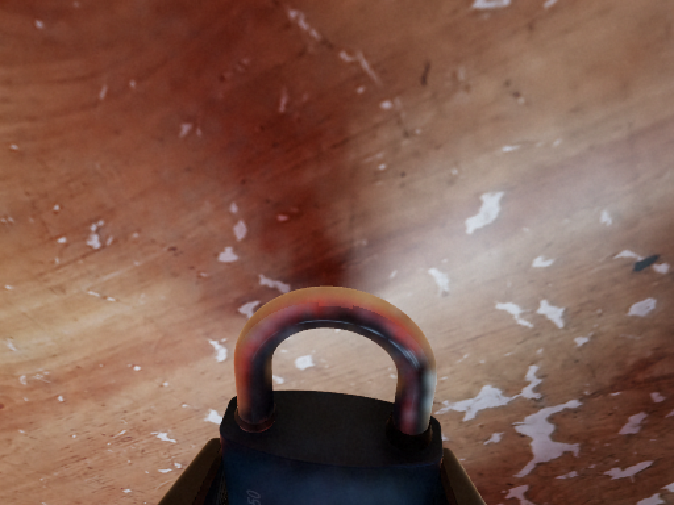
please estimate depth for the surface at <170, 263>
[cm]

12.2 cm.

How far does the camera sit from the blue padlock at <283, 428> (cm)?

8.2 cm.

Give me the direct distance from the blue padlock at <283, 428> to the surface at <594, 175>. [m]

0.082 m.

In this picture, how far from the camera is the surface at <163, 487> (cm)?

17.1 cm.

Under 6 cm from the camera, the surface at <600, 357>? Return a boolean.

False

